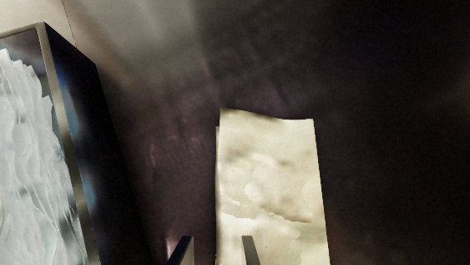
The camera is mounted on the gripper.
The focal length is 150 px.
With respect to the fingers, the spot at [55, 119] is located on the left.
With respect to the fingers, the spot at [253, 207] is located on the right.
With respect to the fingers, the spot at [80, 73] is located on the left.
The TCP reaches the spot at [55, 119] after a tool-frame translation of 5.6 inches left, 3.7 inches up and 0.8 inches forward.
